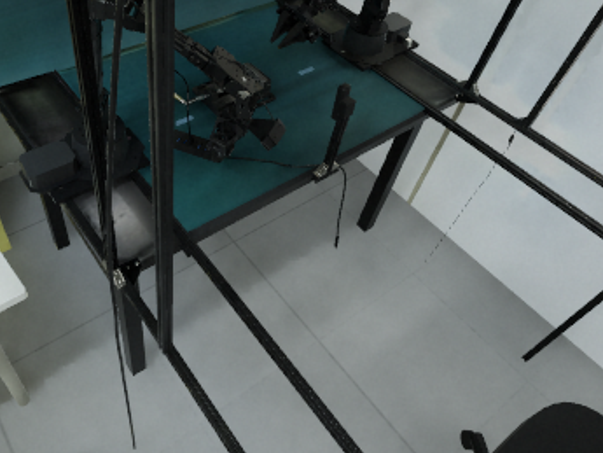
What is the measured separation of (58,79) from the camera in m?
1.361

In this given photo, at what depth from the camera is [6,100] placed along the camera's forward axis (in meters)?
1.301

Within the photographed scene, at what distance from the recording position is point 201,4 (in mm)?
1625

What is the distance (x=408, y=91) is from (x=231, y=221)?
735 millimetres

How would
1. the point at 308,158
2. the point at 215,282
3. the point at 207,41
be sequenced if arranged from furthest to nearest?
the point at 207,41 > the point at 308,158 > the point at 215,282

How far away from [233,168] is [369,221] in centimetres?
97.8

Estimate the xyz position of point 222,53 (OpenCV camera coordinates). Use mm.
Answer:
(-162, -356, 1031)

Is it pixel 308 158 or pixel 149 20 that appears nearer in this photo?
pixel 149 20

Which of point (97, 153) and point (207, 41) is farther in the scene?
point (207, 41)

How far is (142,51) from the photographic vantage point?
1.530 metres

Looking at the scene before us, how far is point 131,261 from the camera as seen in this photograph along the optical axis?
1077 millimetres

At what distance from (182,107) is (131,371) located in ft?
2.829

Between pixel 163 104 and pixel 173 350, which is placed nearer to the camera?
pixel 163 104

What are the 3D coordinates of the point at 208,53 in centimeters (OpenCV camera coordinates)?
(-18.5, -34.7, 100.1)

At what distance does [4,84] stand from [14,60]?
0.075m

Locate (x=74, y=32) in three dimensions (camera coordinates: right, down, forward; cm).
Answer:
(-27.8, -23.8, 58.5)

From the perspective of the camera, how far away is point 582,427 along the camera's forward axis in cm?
135.9

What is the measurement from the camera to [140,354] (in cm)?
157.5

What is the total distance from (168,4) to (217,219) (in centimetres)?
80.3

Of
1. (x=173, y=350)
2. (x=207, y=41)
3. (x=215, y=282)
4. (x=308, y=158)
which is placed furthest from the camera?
(x=207, y=41)

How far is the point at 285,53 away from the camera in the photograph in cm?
165.0

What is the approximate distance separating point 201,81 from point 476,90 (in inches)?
32.76

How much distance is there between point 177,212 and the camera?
117.9 cm
